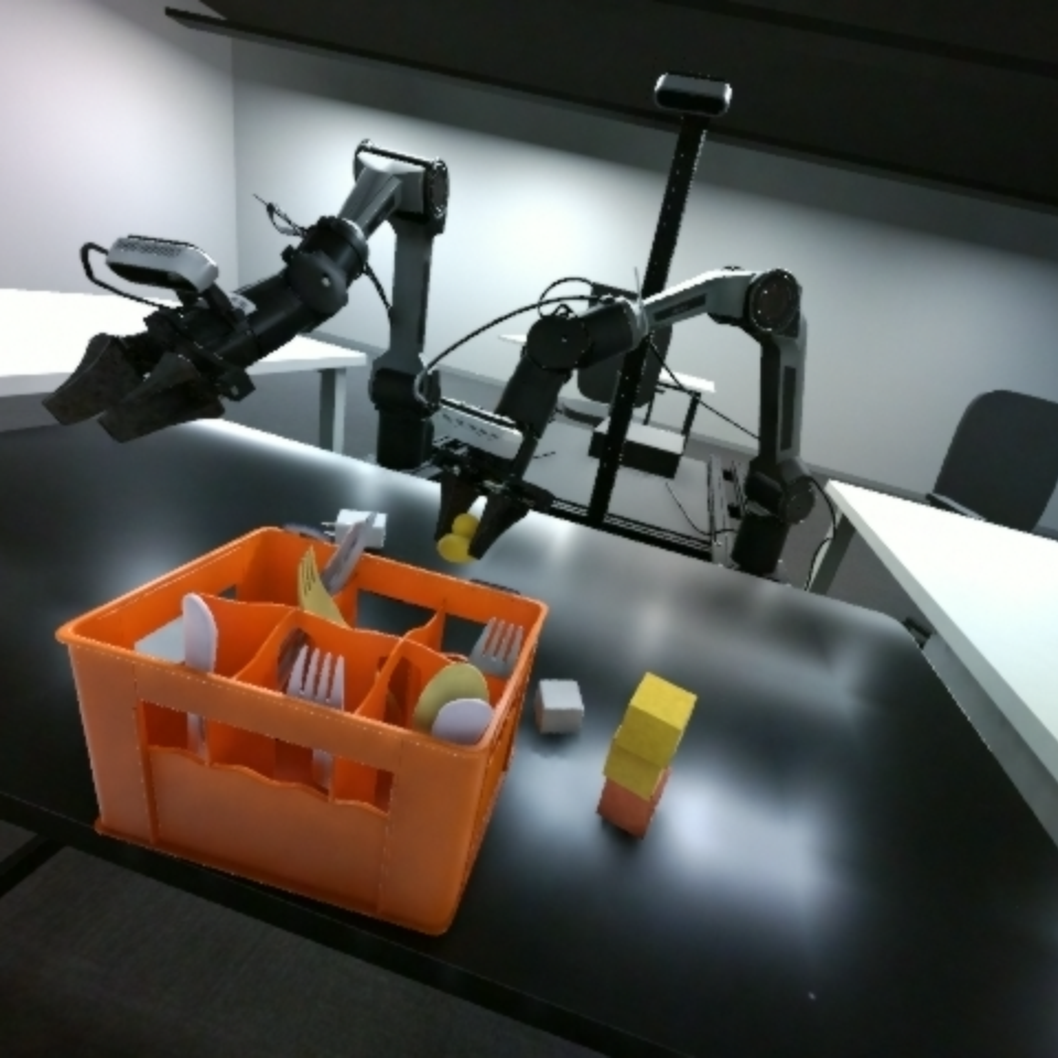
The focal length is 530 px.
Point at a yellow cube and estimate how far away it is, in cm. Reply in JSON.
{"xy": [664, 710], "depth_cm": 31.3}
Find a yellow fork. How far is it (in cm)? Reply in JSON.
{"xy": [309, 578], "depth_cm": 29.2}
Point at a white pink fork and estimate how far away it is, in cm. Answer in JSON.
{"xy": [338, 679], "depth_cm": 22.1}
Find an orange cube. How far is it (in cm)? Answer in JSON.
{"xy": [620, 801], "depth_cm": 34.6}
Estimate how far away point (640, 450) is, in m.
1.320
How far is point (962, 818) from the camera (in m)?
0.431
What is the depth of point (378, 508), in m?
0.708
